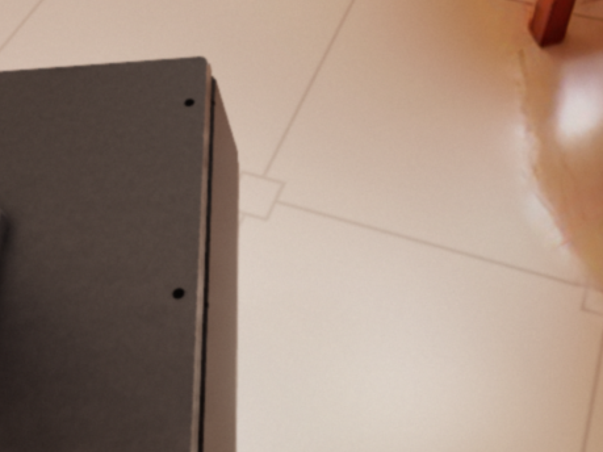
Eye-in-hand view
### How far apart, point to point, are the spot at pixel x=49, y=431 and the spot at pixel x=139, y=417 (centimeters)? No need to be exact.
~6cm

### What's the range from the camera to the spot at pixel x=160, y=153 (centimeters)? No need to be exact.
~66cm

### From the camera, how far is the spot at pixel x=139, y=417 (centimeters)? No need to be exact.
~54cm

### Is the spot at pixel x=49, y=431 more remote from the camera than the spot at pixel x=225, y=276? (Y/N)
N

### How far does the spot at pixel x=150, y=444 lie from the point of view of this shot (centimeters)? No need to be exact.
~53cm

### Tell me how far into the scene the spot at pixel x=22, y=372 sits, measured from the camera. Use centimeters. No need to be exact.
~57cm

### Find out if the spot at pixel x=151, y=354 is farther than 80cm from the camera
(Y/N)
N

